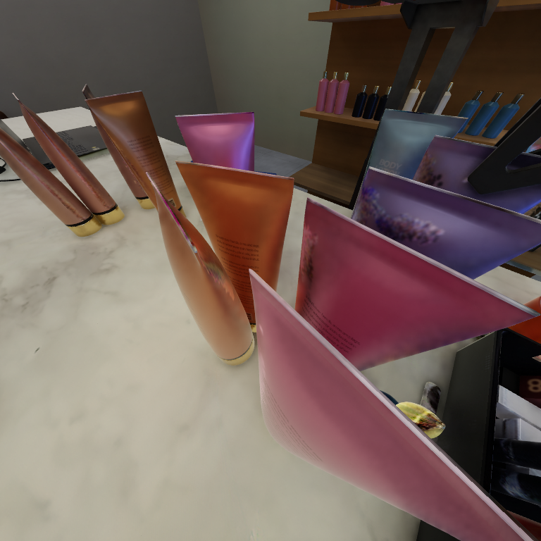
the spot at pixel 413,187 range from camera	3.6 inches
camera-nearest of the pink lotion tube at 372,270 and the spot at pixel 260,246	the pink lotion tube at 372,270
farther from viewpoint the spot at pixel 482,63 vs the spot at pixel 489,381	the spot at pixel 482,63
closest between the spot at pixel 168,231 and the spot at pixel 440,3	the spot at pixel 168,231
